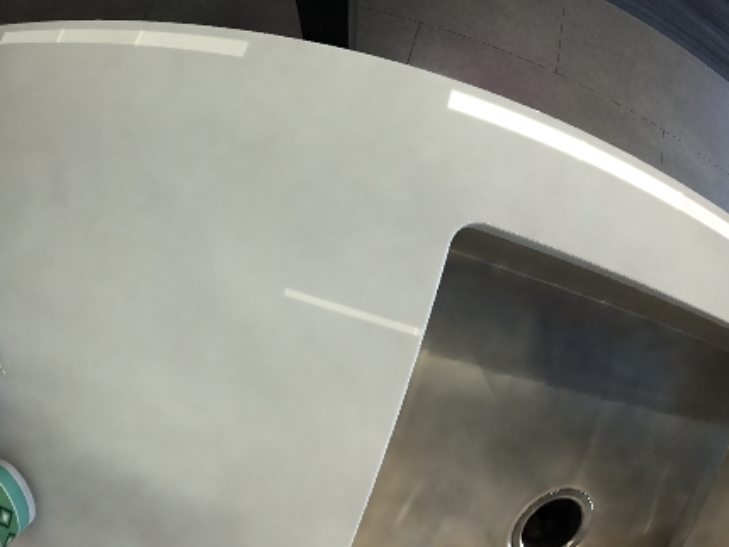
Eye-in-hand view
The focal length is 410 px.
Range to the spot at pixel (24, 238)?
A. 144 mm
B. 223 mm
B
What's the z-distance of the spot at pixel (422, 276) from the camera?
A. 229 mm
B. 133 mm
A
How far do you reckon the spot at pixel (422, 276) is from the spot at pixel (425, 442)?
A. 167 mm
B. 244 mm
B
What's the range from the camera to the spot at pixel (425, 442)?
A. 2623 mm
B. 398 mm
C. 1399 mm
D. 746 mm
B
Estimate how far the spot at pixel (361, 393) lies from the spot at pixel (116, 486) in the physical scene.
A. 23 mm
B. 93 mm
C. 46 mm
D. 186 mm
D
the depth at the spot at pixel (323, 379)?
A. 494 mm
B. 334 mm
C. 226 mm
C
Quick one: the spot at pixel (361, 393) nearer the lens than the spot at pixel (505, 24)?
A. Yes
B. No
A
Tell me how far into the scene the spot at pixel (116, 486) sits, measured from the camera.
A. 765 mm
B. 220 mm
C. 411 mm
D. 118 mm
B
